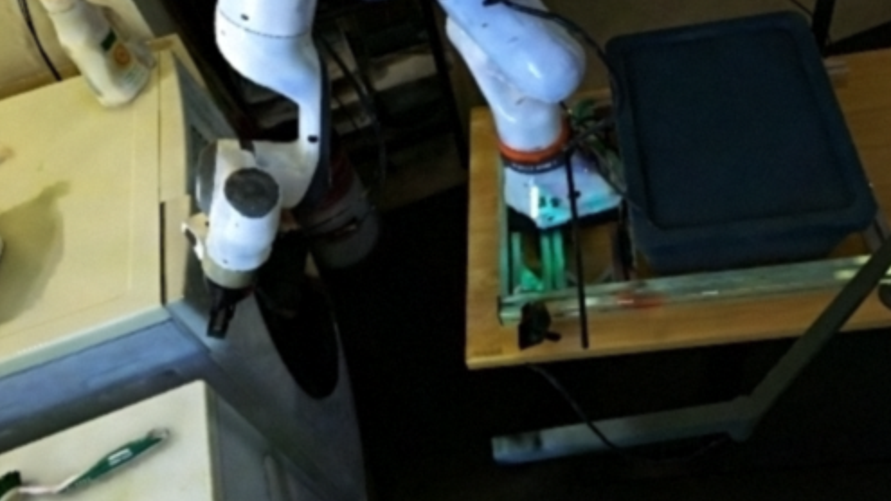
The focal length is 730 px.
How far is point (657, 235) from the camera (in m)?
1.135
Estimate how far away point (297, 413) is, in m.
1.421
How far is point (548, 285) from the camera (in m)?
1.242
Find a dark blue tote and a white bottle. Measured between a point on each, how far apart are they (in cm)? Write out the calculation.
Dark blue tote: at (738, 109), depth ≈ 125.6 cm
White bottle: at (103, 36), depth ≈ 133.7 cm
Difference across the image ≈ 115.2 cm
Depth difference = 133.7 − 125.6 = 8.1 cm
Straight-line distance = √(difference across the image² + depth difference²) = √(115.2² + 8.1²) = 115.5 cm
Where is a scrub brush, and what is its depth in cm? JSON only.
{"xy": [116, 458], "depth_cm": 101.1}
